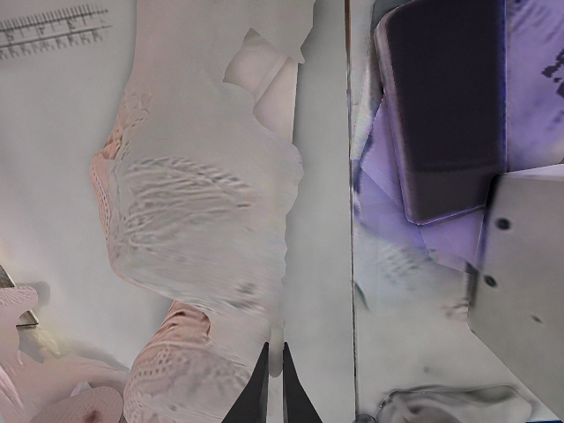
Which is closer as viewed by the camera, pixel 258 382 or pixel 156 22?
pixel 258 382

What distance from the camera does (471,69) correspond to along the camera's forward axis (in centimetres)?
11.9

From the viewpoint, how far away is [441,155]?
5.31 inches

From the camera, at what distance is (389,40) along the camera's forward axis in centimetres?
11.6

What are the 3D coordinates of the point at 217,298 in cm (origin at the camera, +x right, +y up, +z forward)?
(-4.3, -5.7, 11.0)

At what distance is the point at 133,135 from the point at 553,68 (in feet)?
1.005

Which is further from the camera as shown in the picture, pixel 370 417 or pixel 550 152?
pixel 370 417

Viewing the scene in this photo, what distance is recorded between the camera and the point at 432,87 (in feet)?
0.403

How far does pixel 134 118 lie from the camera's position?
118 millimetres

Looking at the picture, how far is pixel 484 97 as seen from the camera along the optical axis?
0.405ft

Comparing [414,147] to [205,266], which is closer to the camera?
[205,266]

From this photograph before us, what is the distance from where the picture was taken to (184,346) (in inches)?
5.46

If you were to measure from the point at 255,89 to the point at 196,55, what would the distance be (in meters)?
0.042

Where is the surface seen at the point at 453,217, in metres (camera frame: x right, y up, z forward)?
(0.158, -0.005, 0.154)

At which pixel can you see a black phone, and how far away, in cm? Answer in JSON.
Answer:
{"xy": [441, 92], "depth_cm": 12.3}

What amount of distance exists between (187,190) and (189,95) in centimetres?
6.7

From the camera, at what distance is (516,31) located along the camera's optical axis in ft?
0.381

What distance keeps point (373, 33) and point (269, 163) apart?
130mm
